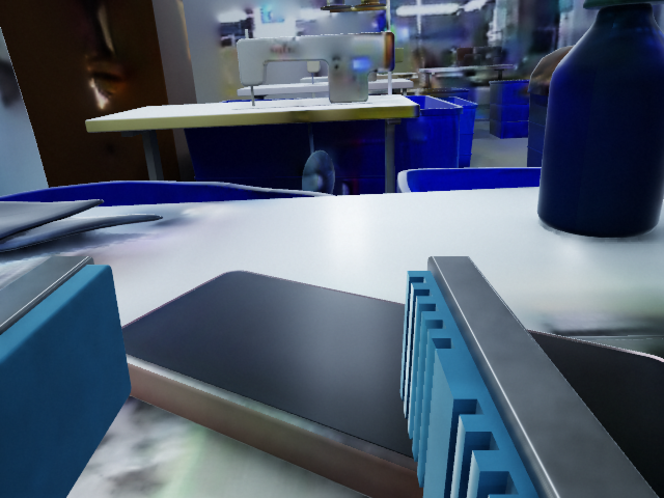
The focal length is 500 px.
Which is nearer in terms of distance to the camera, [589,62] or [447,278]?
[447,278]

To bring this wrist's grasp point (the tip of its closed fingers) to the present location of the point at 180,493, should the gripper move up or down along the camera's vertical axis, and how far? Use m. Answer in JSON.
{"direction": "down", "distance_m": 0.051}

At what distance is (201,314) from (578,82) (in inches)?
9.07

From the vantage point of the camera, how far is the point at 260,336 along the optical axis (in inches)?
6.68

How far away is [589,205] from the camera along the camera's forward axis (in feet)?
0.927

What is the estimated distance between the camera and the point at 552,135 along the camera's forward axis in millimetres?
293

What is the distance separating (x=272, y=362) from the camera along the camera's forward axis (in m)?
0.154

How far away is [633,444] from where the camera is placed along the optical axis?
0.115 meters

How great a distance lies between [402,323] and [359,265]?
0.097 meters

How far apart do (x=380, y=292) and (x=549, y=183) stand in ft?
0.457

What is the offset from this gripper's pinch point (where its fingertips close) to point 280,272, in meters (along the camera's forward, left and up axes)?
(0.192, 0.017, -0.001)

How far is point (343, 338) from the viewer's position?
16.6 cm

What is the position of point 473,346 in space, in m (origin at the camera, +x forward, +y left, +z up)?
(0.048, -0.014, -0.009)

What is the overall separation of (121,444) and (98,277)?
0.102 meters

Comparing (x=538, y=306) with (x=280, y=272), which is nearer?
(x=538, y=306)

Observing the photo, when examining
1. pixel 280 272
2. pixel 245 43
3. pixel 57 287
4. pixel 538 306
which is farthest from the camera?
pixel 245 43

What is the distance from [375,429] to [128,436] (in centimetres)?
7.7

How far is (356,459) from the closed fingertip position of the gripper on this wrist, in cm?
6.2

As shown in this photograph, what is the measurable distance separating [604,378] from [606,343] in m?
0.052

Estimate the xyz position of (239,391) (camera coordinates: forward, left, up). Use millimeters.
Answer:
(141, 26, -40)

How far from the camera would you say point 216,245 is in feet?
1.018

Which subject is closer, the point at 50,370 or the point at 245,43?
the point at 50,370

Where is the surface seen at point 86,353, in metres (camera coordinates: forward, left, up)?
(0.062, 0.031, -0.013)

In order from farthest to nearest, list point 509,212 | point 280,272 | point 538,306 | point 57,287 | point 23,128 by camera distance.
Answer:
point 23,128, point 509,212, point 280,272, point 538,306, point 57,287

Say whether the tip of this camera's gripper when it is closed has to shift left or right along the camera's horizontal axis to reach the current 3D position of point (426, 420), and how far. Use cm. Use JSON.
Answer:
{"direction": "right", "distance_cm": 2.1}

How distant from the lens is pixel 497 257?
270 mm

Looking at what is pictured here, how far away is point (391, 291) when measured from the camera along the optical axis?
23.7cm
